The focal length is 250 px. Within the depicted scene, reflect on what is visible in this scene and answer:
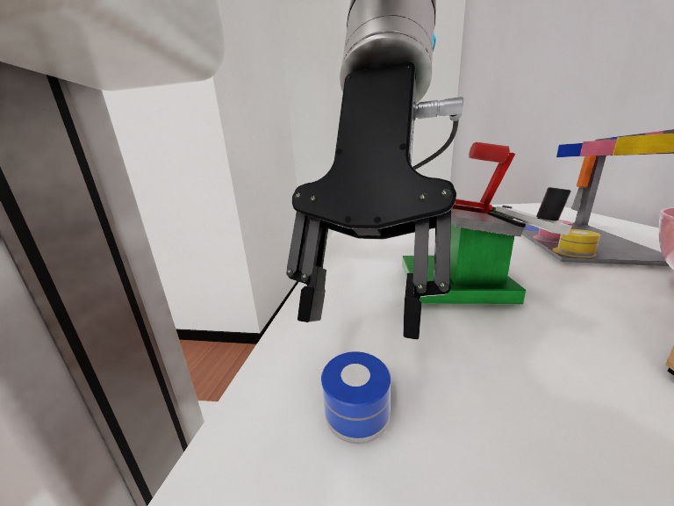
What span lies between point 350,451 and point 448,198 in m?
0.135

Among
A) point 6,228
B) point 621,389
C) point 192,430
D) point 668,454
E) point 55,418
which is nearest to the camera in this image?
point 668,454

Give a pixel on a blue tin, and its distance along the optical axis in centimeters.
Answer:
(366, 387), 13.0 centimeters

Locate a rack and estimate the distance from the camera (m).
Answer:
[633,255], 0.321 m

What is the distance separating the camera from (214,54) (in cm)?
25.7

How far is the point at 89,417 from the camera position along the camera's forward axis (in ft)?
0.965

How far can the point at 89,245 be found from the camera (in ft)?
0.971

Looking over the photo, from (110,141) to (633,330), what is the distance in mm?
579

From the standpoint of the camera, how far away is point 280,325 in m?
0.234

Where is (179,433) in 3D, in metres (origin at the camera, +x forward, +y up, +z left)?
(0.427, -0.306, 0.268)

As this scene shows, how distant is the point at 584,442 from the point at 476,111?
60.89 inches

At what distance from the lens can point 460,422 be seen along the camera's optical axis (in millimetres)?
138

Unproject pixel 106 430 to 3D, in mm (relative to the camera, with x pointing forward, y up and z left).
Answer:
(311, -220, 285)

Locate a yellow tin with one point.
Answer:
(582, 245)

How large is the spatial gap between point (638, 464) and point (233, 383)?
21.7cm

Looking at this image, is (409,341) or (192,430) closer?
(409,341)

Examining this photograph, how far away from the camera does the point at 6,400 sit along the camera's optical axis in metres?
0.230

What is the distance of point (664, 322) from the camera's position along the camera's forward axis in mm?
207

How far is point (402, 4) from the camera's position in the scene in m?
0.138

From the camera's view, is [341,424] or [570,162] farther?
[570,162]
